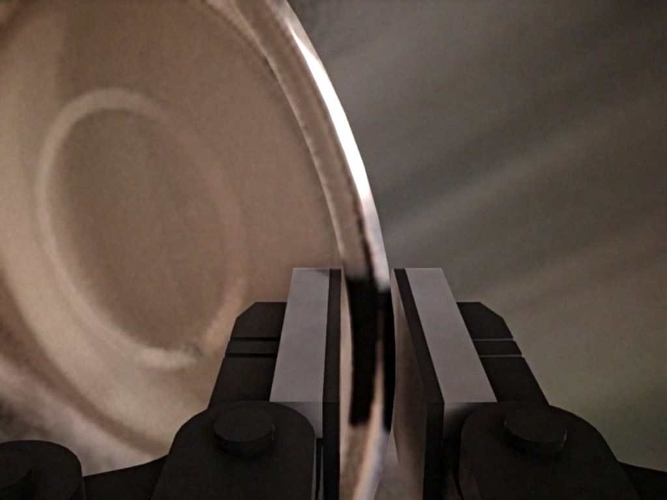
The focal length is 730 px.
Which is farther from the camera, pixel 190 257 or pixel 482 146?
pixel 482 146

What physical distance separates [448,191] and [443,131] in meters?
0.019

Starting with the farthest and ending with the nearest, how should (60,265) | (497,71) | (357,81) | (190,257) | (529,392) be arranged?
(357,81), (497,71), (60,265), (190,257), (529,392)

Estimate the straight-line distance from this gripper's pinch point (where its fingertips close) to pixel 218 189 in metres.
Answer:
0.054

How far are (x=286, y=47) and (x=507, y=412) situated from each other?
0.166 ft

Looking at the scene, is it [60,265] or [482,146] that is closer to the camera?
[60,265]

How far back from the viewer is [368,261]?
92 millimetres

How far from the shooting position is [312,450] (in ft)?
0.198

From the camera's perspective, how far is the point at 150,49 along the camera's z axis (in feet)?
0.460

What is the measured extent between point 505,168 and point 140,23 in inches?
4.50

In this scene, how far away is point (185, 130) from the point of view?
0.140 metres

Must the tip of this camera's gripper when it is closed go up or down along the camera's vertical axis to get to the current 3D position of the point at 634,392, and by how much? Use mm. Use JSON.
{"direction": "down", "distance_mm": 27}

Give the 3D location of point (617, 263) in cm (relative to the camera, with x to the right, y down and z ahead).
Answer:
(7.9, 0.4, 20.3)

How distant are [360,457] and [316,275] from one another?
0.087 ft

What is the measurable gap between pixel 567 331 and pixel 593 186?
0.147ft

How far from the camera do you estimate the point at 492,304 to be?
0.747ft

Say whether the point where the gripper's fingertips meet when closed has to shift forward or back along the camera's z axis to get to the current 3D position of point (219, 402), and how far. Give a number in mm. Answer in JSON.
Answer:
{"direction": "back", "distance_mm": 24}

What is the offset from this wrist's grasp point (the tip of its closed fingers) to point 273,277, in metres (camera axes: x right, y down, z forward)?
(-0.016, -0.009, 0.039)

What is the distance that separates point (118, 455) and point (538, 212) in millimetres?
131

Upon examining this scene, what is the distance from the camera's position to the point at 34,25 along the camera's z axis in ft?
0.510

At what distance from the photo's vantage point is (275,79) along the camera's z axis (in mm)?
126

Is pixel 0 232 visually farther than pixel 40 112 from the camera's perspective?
Yes

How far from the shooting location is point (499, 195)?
0.706 feet

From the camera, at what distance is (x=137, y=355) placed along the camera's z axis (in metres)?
0.167

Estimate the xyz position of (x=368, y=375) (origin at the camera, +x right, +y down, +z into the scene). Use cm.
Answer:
(0.5, 1.7, 9.7)

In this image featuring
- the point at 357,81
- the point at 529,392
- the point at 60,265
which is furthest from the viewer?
the point at 357,81

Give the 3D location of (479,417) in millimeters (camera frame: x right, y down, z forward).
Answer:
(13, 15, 65)
